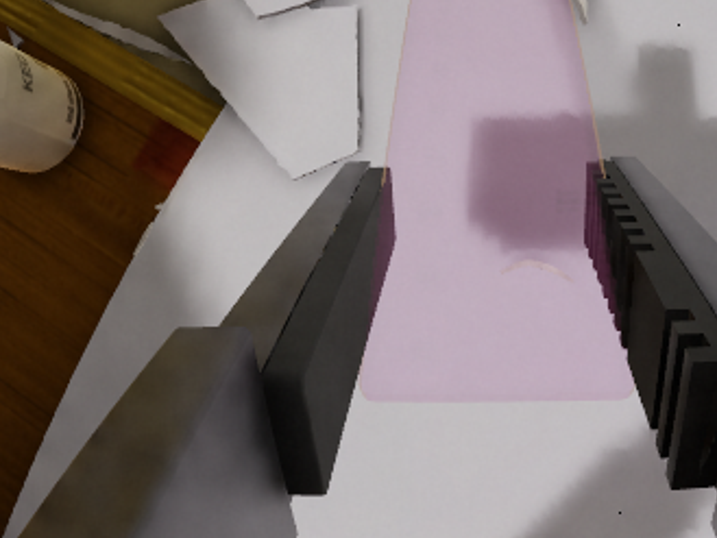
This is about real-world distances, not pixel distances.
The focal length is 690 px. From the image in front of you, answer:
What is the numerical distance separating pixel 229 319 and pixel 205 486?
0.02 meters

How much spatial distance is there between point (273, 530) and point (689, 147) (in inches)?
12.79

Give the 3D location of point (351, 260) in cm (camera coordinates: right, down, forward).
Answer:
(-0.1, -0.1, 6.7)

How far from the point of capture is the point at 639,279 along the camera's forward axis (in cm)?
5.9

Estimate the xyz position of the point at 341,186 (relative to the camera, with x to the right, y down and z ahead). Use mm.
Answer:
(-2, -10, 87)

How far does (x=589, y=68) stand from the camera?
31.4cm

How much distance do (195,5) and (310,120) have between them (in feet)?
0.28

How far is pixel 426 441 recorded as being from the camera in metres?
0.32

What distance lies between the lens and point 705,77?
0.31 meters

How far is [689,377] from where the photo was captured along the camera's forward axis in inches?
1.72

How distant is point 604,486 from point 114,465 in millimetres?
327

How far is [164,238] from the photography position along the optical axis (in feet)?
1.05

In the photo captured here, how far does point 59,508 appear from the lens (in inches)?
1.21

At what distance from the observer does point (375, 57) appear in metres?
0.32

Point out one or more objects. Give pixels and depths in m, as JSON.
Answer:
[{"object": "pink plastic ruler", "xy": [500, 120], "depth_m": 0.092}, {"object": "white foam offcut", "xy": [280, 88], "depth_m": 0.312}]
